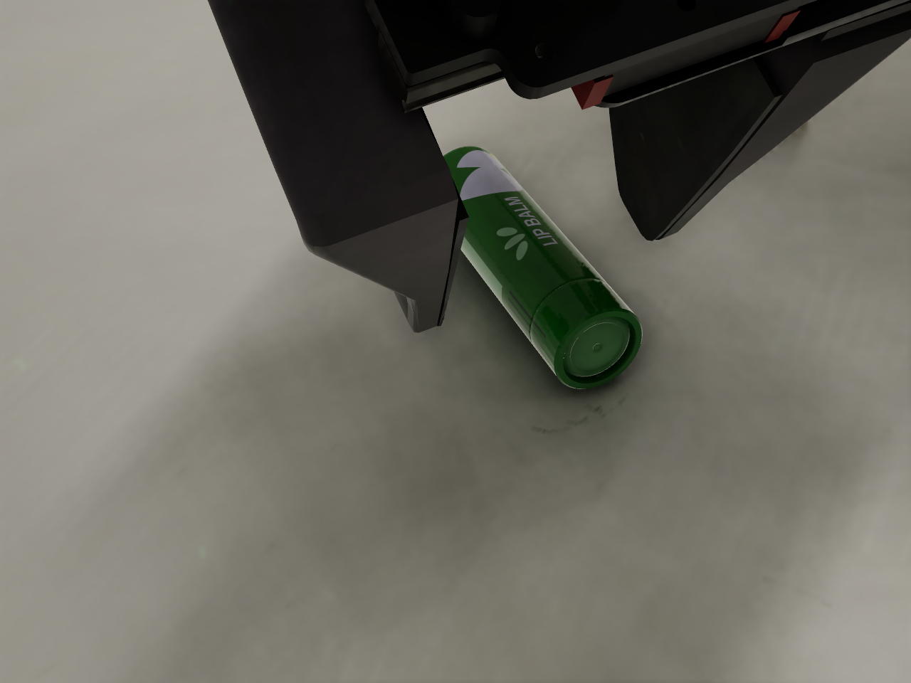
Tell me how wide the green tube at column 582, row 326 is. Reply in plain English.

The green tube at column 582, row 326 is roughly 0.7 inches across.

